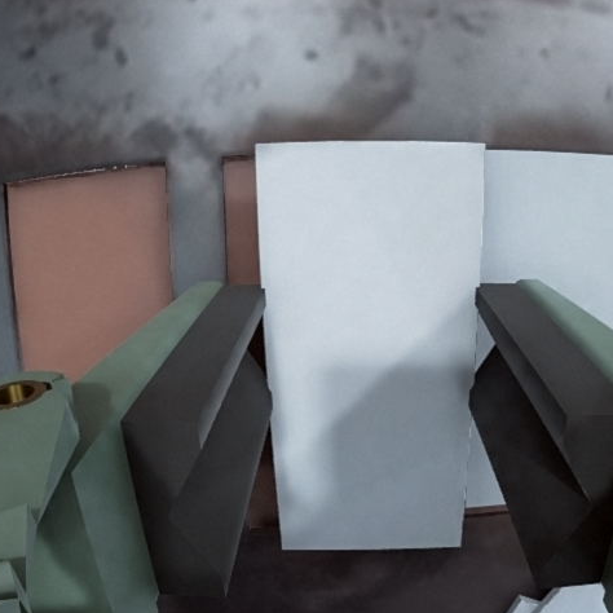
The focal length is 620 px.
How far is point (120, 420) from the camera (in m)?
0.054
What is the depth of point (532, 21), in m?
0.105
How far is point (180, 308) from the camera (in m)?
0.084
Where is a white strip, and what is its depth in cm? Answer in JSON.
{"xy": [401, 229], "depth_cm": 9.4}
